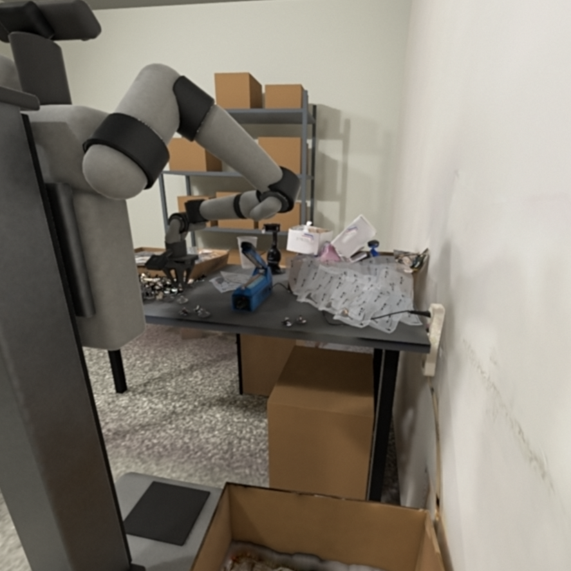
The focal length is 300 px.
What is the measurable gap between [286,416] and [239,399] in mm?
739

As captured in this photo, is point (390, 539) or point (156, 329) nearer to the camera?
point (390, 539)

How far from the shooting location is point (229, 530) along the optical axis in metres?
0.721

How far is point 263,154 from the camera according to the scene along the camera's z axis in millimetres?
594

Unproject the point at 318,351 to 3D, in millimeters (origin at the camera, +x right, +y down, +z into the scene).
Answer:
(160, 284, 1291)

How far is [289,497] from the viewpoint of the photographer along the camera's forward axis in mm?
660

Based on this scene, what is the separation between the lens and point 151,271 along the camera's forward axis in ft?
3.822

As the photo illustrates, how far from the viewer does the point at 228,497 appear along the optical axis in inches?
27.54

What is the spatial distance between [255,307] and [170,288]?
0.313 meters

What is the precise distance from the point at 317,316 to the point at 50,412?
0.573 m

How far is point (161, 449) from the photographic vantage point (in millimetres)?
1384

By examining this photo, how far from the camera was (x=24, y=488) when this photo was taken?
0.538m

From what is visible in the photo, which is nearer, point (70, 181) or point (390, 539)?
point (70, 181)

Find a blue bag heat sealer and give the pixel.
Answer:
(255, 291)

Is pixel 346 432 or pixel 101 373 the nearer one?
pixel 346 432

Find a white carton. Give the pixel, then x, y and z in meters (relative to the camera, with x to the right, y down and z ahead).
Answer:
(303, 241), at (0.082, -0.168, 1.105)

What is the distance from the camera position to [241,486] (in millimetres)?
679

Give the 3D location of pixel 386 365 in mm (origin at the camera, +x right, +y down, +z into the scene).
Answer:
(289, 219, 795)

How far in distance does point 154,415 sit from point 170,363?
0.478m

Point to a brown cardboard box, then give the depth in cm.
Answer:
[322,519], 66.0 cm
